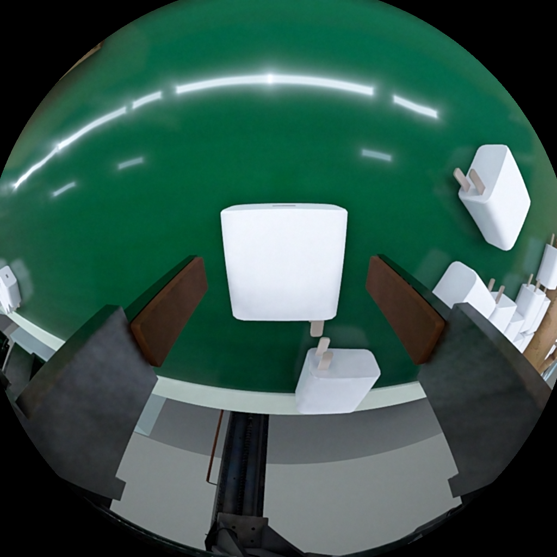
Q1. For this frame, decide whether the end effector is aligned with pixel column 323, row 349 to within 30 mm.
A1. No

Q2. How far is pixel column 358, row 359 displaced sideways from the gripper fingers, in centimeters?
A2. 5.2 cm to the right, roughly.

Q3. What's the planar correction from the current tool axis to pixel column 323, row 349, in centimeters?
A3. Move 2.6 cm to the right and 6.3 cm down.

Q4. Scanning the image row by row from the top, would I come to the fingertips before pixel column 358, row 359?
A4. Yes.

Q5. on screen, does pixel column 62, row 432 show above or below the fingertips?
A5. Pixel column 62, row 432 appears below the fingertips in the photo.

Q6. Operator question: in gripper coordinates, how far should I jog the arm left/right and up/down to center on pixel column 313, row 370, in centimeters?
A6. Aligning the claw with pixel column 313, row 370 in the tool frame takes 1.8 cm to the right and 6.9 cm down.

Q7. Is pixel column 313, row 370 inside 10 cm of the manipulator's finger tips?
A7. Yes

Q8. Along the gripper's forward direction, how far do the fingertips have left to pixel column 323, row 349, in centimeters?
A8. Approx. 1.9 cm.

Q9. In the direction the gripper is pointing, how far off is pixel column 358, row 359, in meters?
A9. Approximately 0.016 m.

